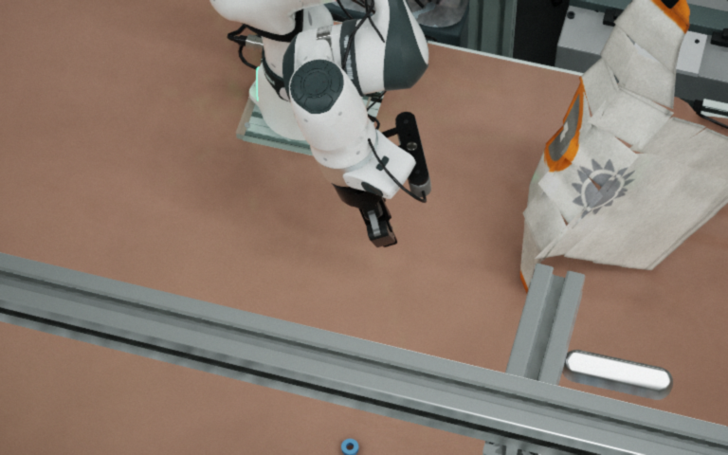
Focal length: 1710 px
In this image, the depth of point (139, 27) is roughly 2.89 metres.
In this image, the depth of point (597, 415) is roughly 1.24 metres.
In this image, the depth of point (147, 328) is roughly 1.27 metres.
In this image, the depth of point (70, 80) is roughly 2.84 metres.
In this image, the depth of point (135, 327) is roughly 1.27 metres.
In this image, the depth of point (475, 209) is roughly 2.69 metres.
